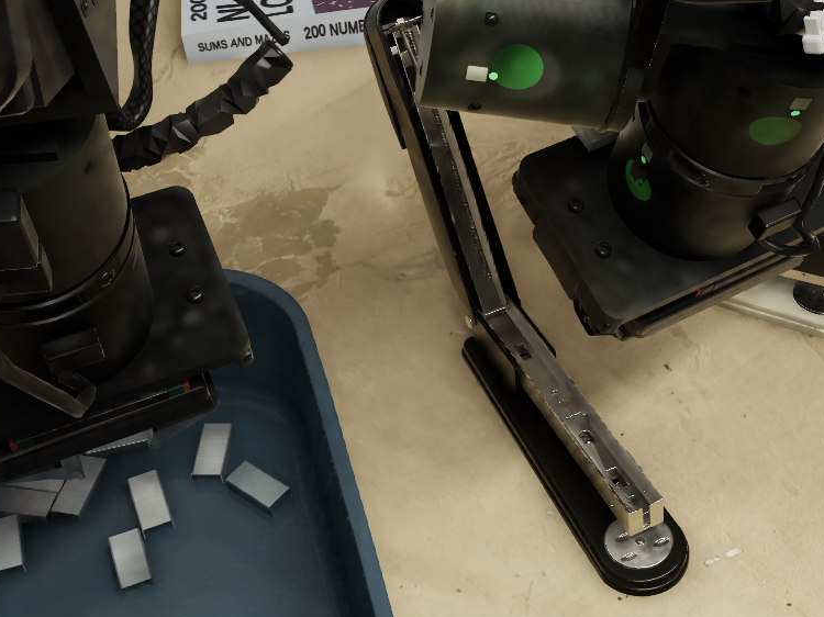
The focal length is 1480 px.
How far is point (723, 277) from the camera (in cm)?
49.1
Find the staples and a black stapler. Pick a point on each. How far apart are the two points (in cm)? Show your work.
Staples: pixel (213, 450), depth ≈ 62.9 cm
Black stapler: pixel (630, 564), depth ≈ 57.7 cm
Gap in the image plane ≈ 17.6 cm
Depth gap = 62.9 − 57.7 = 5.2 cm
Distance = √(gap in the image plane² + depth gap²) = √(17.6² + 5.2²) = 18.4 cm
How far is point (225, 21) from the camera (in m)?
0.826
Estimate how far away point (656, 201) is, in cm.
46.3
